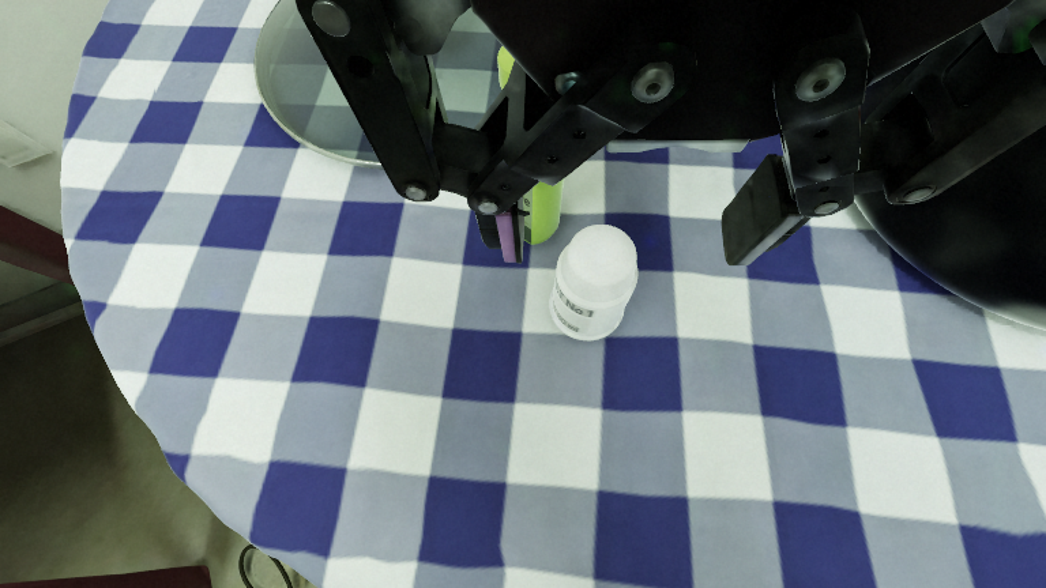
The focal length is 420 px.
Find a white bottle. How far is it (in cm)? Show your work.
Position in the image: (593, 298)
Edge pixels: (555, 269), (631, 295)
Apparent size = sqrt((631 - 555)^2 + (295 - 269)^2) = 80 px
True size ≈ 3.8 cm
Distance from the camera = focal length * true size / apparent size = 420 * 3.8 / 80 = 19.9 cm
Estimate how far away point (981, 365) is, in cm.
23.3
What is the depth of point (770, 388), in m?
0.232
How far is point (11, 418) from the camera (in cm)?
98.6
